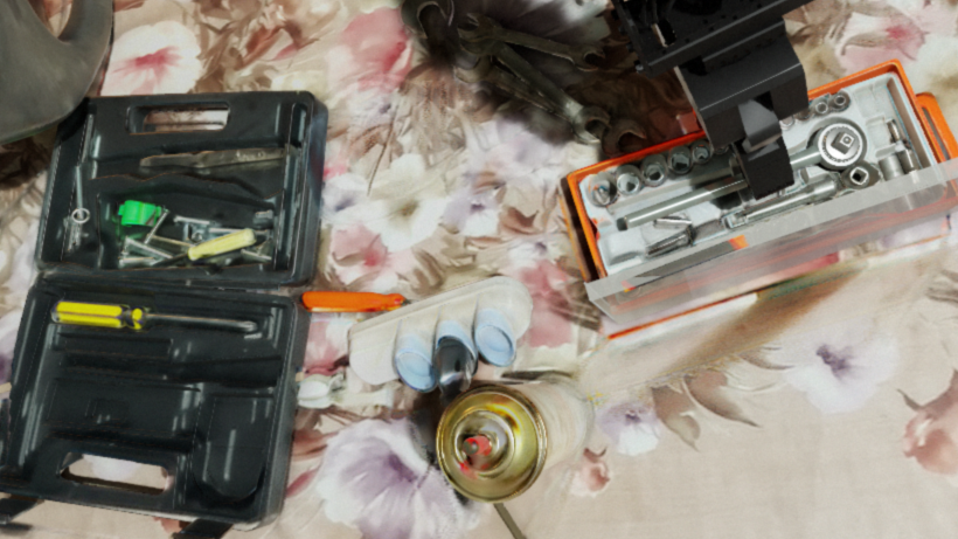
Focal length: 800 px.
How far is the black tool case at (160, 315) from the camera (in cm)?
61.5
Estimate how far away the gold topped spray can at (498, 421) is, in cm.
41.5
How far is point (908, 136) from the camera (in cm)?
55.0
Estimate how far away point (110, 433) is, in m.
0.604
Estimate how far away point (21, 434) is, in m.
0.628
